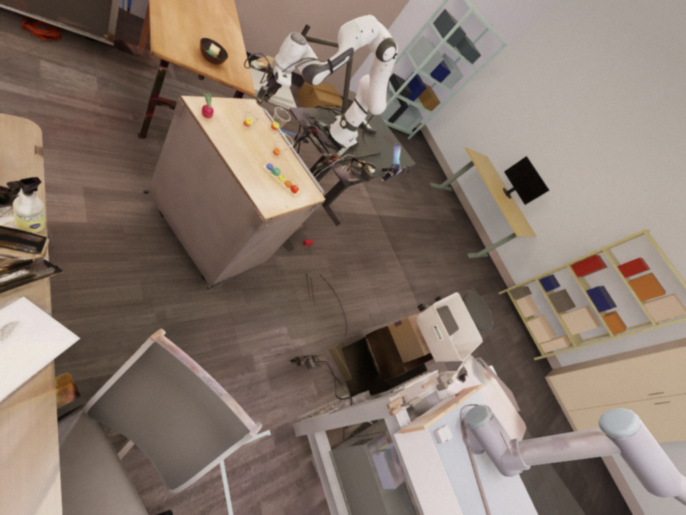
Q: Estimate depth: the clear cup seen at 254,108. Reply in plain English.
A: It's roughly 1.66 m from the lens.
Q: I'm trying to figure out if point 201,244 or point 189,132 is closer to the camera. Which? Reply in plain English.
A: Point 189,132 is nearer.
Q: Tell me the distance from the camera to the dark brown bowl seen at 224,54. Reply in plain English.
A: 2.06 m from the camera.
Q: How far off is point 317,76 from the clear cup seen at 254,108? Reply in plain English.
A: About 0.43 m apart.
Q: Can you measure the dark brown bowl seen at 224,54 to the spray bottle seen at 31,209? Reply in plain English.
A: The distance is about 1.59 m.
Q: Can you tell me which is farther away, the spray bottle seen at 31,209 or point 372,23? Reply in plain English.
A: Point 372,23, by depth.
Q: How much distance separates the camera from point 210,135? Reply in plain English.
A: Roughly 1.49 m.
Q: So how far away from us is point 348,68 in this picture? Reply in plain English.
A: Approximately 2.12 m.
